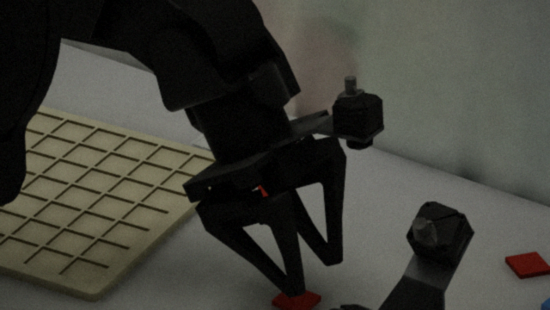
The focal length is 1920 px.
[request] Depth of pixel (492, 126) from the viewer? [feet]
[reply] 4.9 feet
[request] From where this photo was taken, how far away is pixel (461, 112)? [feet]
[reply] 5.0 feet
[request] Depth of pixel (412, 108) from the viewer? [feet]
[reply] 5.0 feet
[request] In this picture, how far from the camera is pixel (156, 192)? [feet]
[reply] 4.8 feet
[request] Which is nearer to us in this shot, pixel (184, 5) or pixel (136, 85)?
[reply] pixel (184, 5)
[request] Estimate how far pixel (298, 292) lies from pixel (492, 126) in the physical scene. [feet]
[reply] 0.9 feet
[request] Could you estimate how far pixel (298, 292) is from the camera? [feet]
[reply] 4.3 feet
